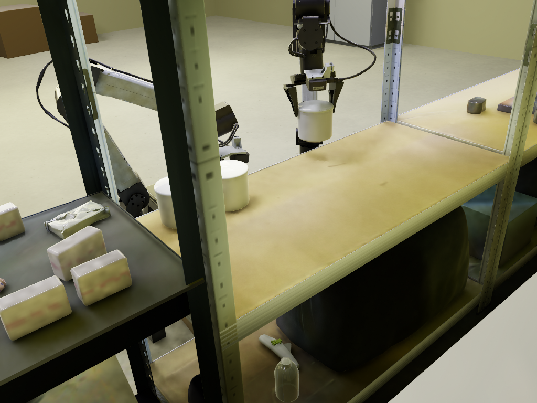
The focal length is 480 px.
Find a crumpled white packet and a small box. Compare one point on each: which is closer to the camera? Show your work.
Crumpled white packet: pixel (95, 212), depth ≈ 80.2 cm
Small box: pixel (24, 301), depth ≈ 56.1 cm
Depths: 56.1 < 80.2
Closer: small box
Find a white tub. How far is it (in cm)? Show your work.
Position in the image: (310, 132)
Edges: (297, 126), (332, 125)
Size in the image = √((332 - 297)² + (126 - 125)²) = 35 px
True size ≈ 8.6 cm
Distance from the camera = focal length × true size / size in the image = 480 × 8.6 / 35 = 117.9 cm
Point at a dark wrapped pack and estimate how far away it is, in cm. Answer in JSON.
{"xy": [476, 104], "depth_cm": 145.0}
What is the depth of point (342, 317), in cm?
110.4
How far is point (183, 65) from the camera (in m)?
0.533
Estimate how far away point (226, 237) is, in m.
0.664
